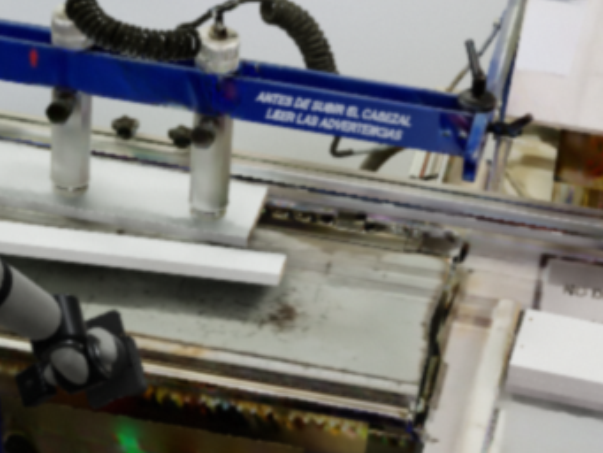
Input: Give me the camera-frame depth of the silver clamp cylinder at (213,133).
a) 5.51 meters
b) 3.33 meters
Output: b)
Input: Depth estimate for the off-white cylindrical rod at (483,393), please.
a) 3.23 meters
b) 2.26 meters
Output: a)
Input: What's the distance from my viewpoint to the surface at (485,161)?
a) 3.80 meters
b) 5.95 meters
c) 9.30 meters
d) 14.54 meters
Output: a)
